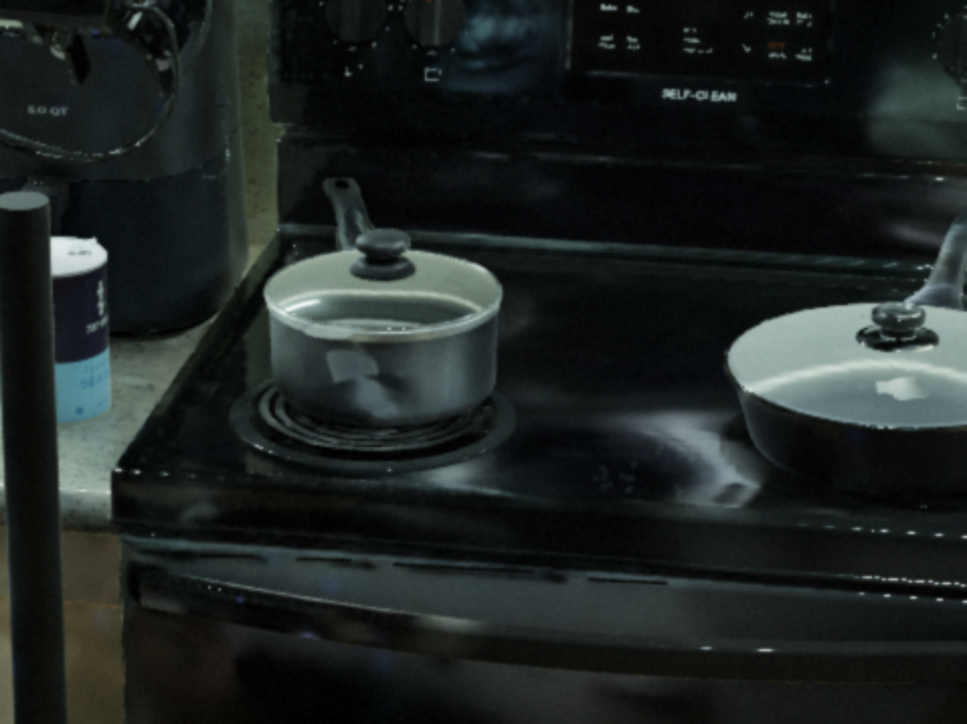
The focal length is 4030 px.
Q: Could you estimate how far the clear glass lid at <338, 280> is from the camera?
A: Approximately 10.6 feet
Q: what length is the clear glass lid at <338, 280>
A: Approximately 0.6 feet
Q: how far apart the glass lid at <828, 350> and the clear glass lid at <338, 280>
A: Approximately 1.3 feet
